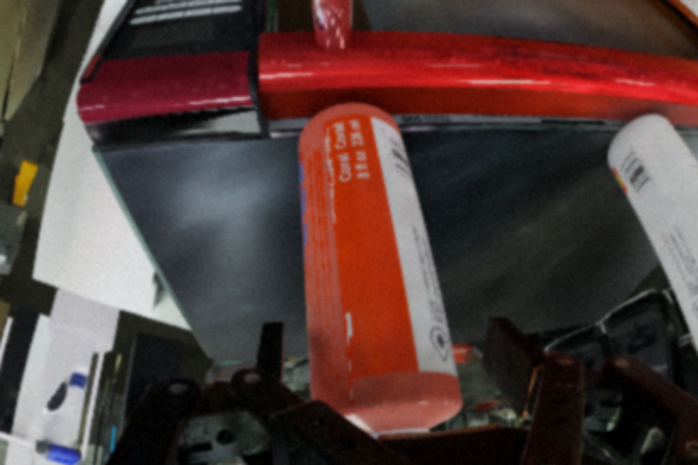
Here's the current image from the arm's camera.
fingertips → pixel (125, 96):
160 mm
end effector line-up move for pixel (451, 336):
127 mm right, 127 mm down
pixel (451, 336) along-axis distance ahead of gripper:
260 mm
